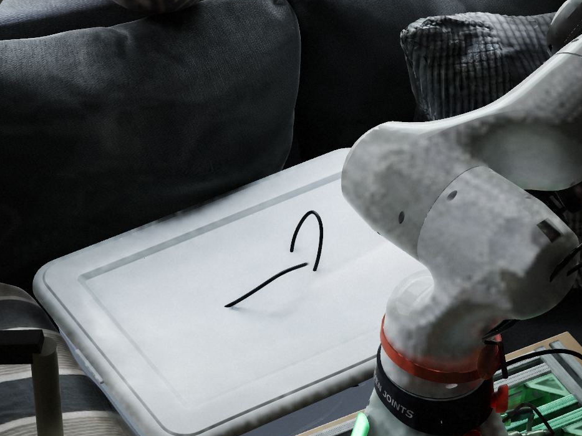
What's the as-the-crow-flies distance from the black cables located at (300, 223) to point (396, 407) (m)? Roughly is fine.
They're about 0.7m apart.
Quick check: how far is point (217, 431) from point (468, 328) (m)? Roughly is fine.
approx 0.5m
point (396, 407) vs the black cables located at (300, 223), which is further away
The black cables located at (300, 223) is farther.
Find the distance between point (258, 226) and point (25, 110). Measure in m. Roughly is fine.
It's about 0.4m.
